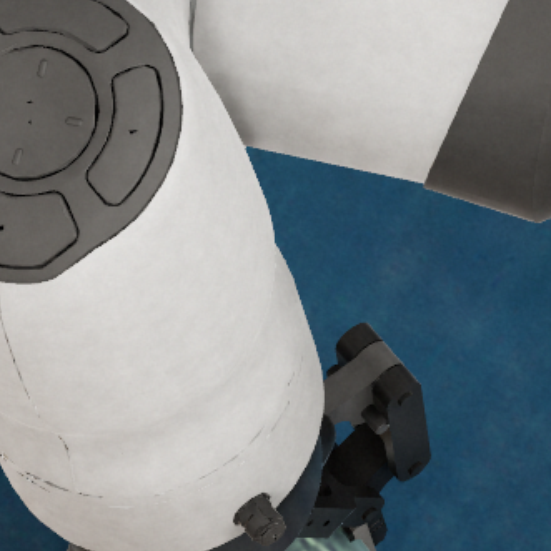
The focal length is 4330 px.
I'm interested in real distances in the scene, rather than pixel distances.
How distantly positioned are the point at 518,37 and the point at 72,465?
160 mm

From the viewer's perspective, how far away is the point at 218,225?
1.002 m

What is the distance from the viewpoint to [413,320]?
1.406 metres

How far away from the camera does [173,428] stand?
1.059m

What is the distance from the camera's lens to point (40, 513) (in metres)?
1.121

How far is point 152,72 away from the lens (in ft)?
3.217

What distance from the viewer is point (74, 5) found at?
98.8 cm

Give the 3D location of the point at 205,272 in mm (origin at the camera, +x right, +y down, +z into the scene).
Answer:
(-16, -1, 1004)

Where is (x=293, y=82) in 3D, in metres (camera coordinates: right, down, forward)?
(0.004, -0.046, 1.039)

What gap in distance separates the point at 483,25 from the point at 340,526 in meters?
0.280

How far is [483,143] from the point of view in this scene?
1030mm

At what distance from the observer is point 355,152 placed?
1054 millimetres

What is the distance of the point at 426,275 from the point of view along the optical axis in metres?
1.410

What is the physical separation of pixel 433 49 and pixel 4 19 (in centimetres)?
10.5

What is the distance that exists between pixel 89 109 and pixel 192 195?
0.101ft

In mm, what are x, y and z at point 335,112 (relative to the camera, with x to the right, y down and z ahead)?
(14, -39, 1041)
